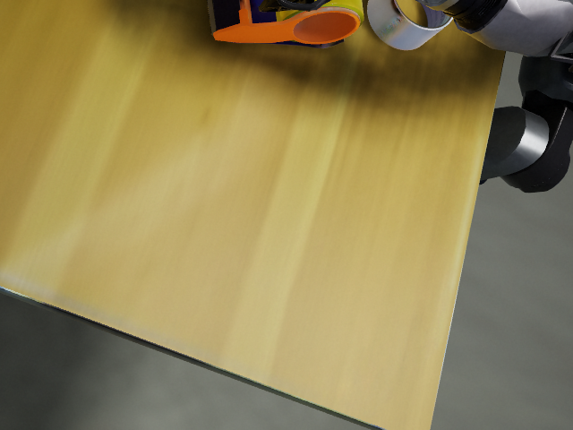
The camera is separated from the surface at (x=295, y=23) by 91.4 cm.
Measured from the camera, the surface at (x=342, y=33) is 96.1 cm away.
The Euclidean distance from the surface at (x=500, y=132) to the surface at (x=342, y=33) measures 32.7 cm.
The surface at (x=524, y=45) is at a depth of 78.7 cm.
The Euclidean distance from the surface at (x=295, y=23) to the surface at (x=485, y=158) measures 39.3 cm.
